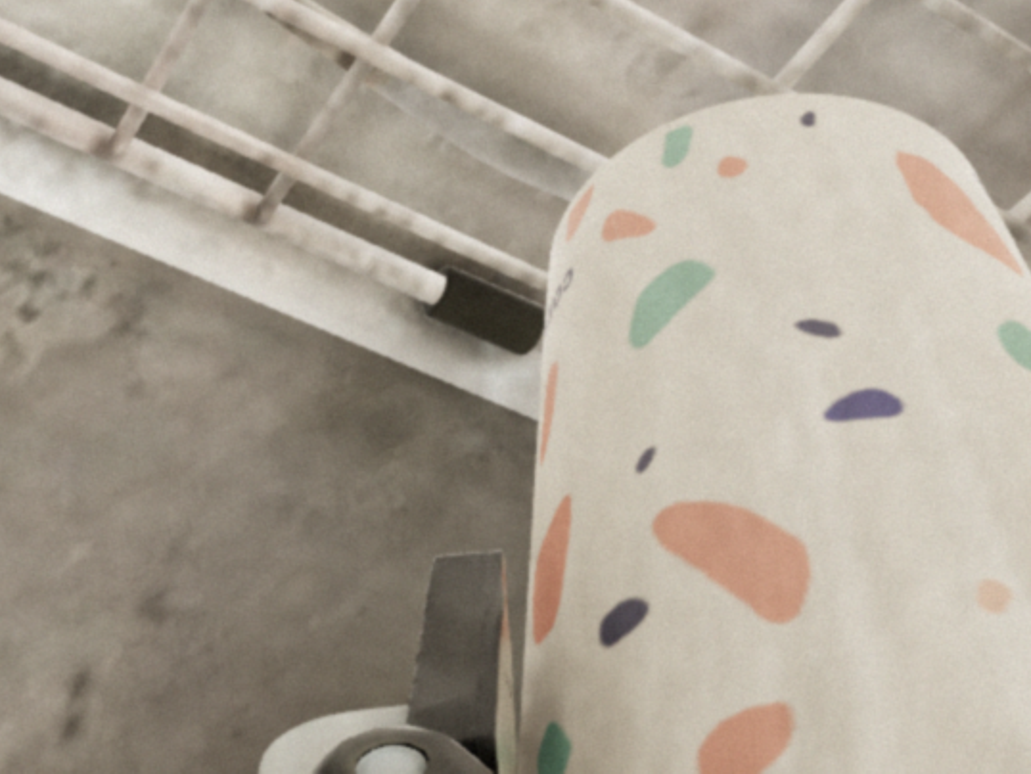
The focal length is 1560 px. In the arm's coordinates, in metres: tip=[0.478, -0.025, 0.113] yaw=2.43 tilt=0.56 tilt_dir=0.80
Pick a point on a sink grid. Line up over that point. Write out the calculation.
Sink grid: at (514, 328)
Where the gripper would land: (796, 254)
Offset right in the image ≈ -0.040 m
Offset up in the image ≈ -0.067 m
Image right, in the arm's axes = (cos(yaw), sin(yaw)) = (cos(2.43), sin(2.43)) = (-0.757, 0.653)
Image up, in the arm's axes = (-sin(yaw), cos(yaw)) = (-0.653, -0.757)
Move = offset right × image right + offset up × image up = -0.040 × (-0.757, 0.653) + (-0.067) × (-0.653, -0.757) = (0.074, 0.025) m
Goal = tip + move = (0.478, -0.025) + (0.074, 0.025) = (0.552, 0.000) m
Length of the move = √(0.074² + 0.025²) = 0.078 m
Already lined up (within 0.02 m)? 0.078 ≥ 0.02, so no
